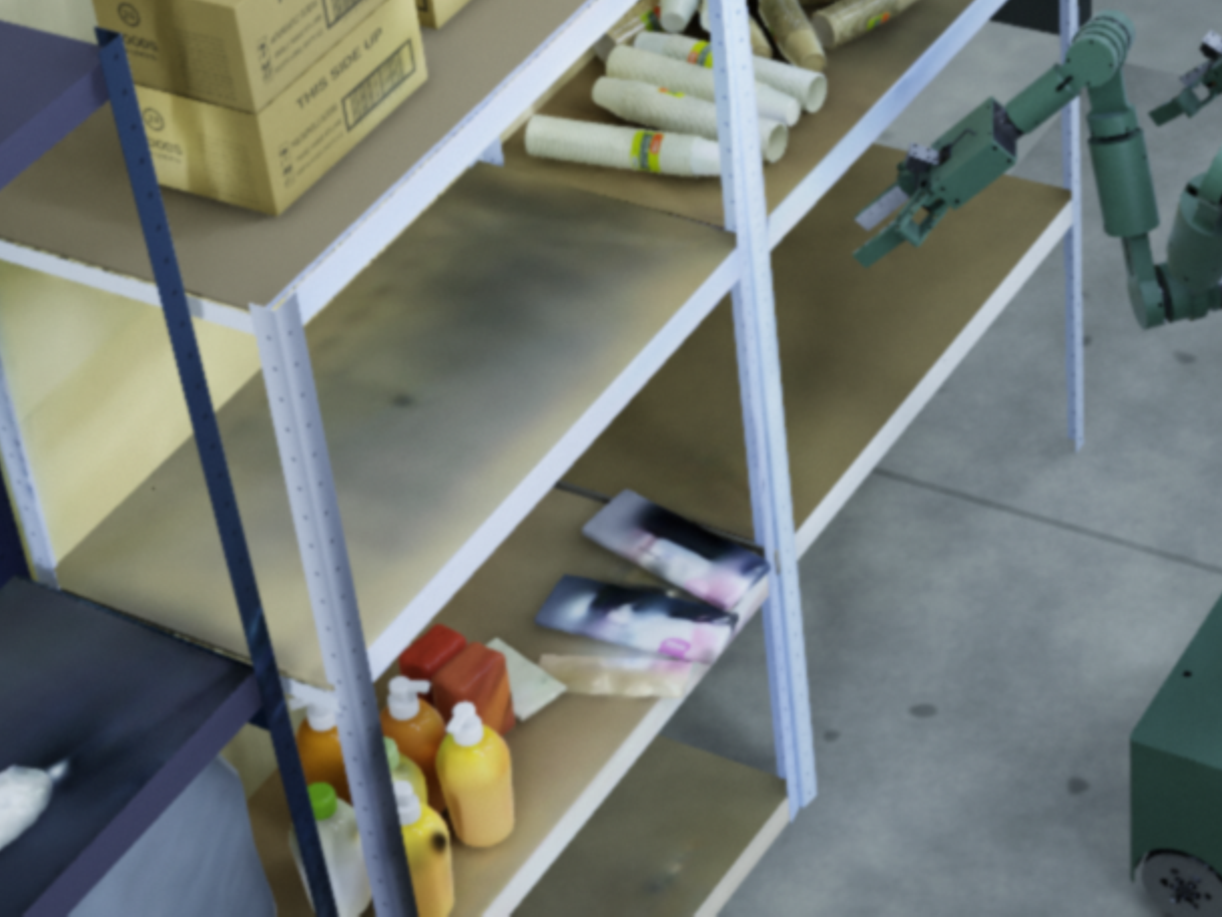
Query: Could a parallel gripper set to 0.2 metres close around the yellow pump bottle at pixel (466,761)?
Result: Yep
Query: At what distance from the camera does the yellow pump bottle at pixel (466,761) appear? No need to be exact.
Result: 3.8 metres
